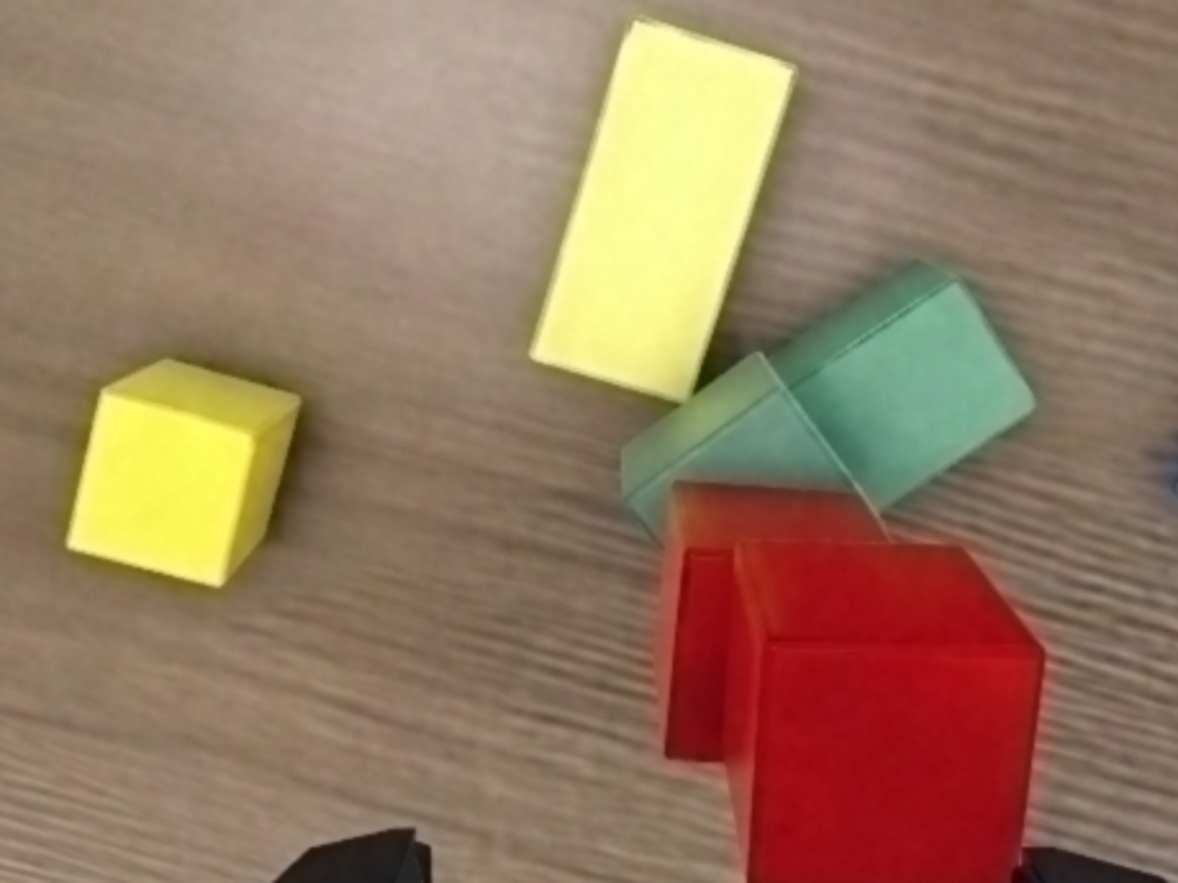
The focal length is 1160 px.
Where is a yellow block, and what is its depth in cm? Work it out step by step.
Pixel: (150, 491)
Opposite edges: (154, 572), (207, 369)
Size in pixels = √((207 - 154)² + (572 - 369)²) = 210 px
Physical size ≈ 4.0 cm
Depth = focal length × physical size / size in pixels = 1160 × 4.0 / 210 = 22.1 cm
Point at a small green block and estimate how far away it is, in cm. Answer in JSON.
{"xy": [748, 440], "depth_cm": 17.2}
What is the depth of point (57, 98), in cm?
21.8
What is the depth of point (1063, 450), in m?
0.23
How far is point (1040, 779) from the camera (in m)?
0.25
